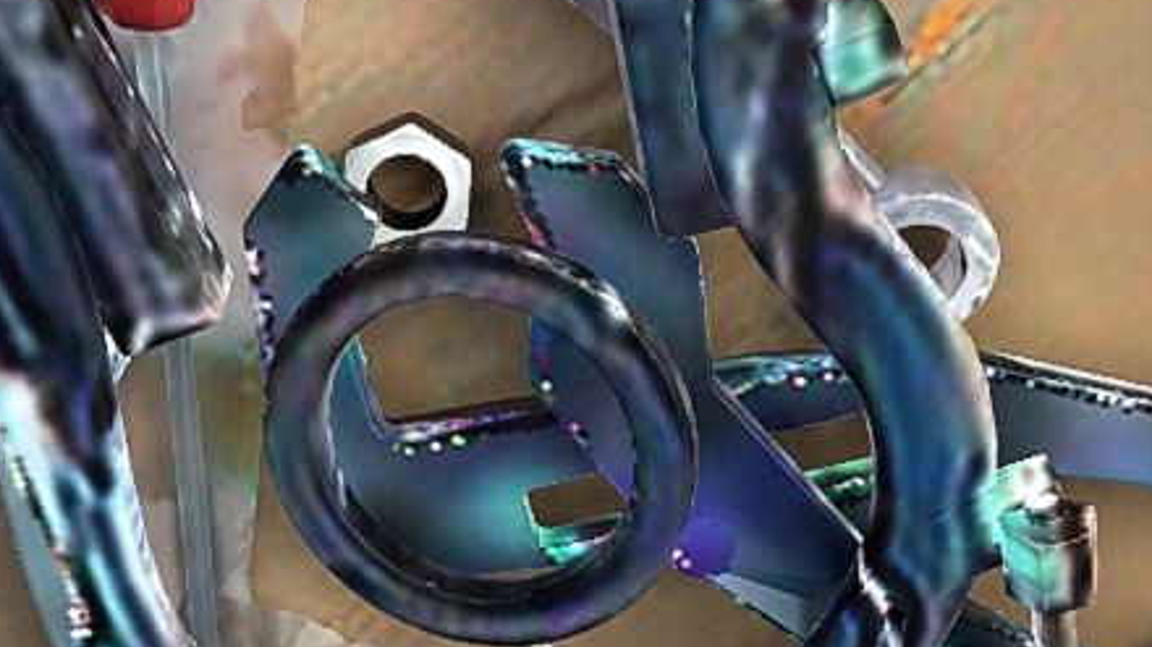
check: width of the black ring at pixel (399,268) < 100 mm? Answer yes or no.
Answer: yes
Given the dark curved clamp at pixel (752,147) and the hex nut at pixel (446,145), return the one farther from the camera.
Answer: the hex nut
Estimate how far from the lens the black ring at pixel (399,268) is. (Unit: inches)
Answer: 5.7 in
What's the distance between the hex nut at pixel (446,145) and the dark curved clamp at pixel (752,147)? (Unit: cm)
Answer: 3.8 cm
